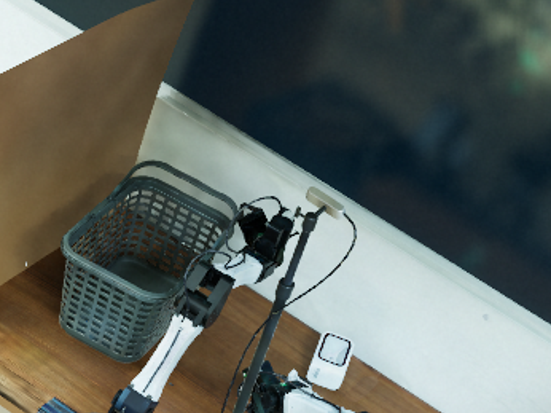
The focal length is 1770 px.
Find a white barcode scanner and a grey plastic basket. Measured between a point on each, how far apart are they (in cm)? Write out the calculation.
White barcode scanner: pixel (322, 372), depth ≈ 443.4 cm
Grey plastic basket: pixel (110, 313), depth ≈ 417.0 cm
Gap in the image plane ≈ 51.0 cm
Depth gap = 443.4 - 417.0 = 26.4 cm
Total distance = √(gap in the image plane² + depth gap²) = √(51.0² + 26.4²) = 57.4 cm
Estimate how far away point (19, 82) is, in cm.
383.7
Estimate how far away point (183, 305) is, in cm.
395.6
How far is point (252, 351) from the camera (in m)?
4.476
